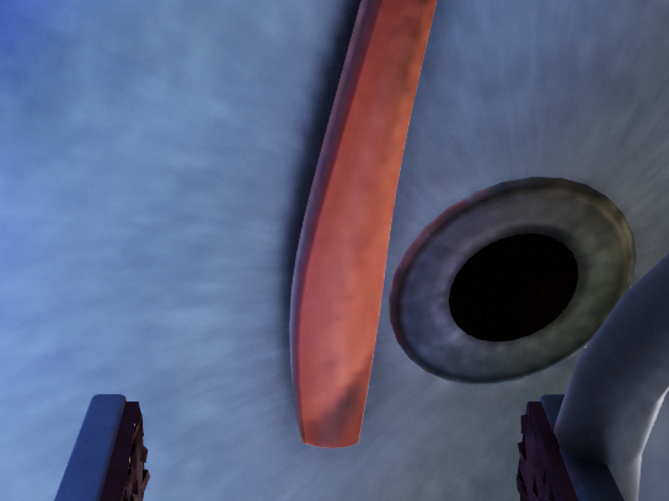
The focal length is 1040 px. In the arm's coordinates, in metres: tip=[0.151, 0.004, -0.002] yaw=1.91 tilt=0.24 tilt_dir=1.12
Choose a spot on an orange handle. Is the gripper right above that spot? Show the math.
Orange handle: at (379, 73)
Going straight down, the gripper lands at: (262, 195)
Offset right in the picture ≈ 0.021 m
Offset up in the picture ≈ 0.035 m
Picture right, in the arm's axes = (cos(yaw), sin(yaw)) = (cos(1.91), sin(1.91)) = (-0.333, 0.943)
Picture up, in the arm's axes = (-sin(yaw), cos(yaw)) = (-0.943, -0.333)
Move = offset right * picture right + offset up * picture up = 0.021 * (-0.333, 0.943) + 0.035 * (-0.943, -0.333) = (-0.040, 0.008) m
Goal = tip + move = (0.151, 0.004) + (-0.040, 0.008) = (0.111, 0.012) m
Distance to move = sqrt((-0.040)^2 + 0.008^2) = 0.041 m
Lined up (within 0.02 m)? 0.041 >= 0.02, so no
